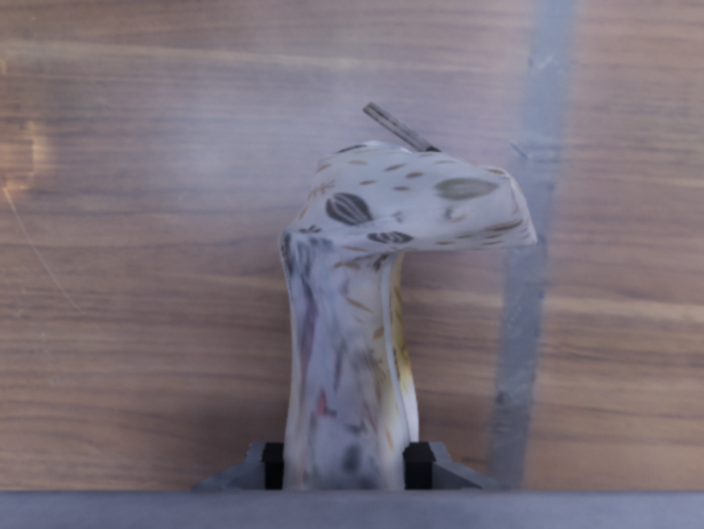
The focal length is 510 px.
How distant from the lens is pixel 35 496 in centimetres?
11.2

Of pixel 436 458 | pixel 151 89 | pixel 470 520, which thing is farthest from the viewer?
pixel 151 89

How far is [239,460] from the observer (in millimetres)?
256

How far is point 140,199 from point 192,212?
0.084ft

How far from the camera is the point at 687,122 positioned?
0.819ft

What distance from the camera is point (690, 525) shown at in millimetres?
107

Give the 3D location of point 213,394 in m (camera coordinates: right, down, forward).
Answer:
(-0.070, 0.065, 0.252)

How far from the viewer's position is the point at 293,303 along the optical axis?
127mm

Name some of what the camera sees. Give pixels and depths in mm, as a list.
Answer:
- patterned pouch (345,352): 130 mm

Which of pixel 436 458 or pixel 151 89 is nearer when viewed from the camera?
pixel 436 458

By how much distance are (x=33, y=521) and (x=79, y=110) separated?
196 millimetres

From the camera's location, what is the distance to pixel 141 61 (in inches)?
9.32

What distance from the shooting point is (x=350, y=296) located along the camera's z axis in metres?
0.129

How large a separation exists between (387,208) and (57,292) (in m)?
0.195

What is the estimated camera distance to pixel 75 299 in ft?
0.805

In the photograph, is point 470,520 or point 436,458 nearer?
point 470,520

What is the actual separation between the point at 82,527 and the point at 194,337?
0.496 ft

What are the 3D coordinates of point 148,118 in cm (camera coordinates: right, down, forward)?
(-9.7, -7.0, 23.9)
